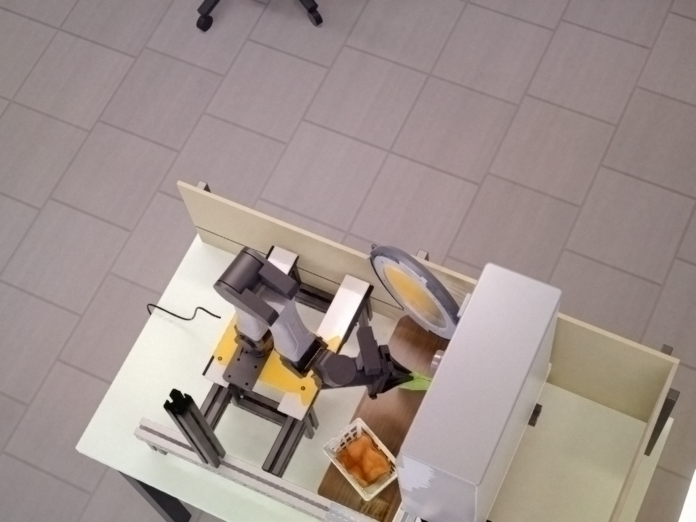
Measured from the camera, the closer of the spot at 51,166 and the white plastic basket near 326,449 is the white plastic basket near 326,449.
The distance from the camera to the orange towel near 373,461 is 2.5 m.
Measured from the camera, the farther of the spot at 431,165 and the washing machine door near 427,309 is the spot at 431,165.
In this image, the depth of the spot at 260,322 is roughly 2.3 m.
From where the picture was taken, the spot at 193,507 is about 3.4 m away.
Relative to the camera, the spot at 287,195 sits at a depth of 3.8 m.
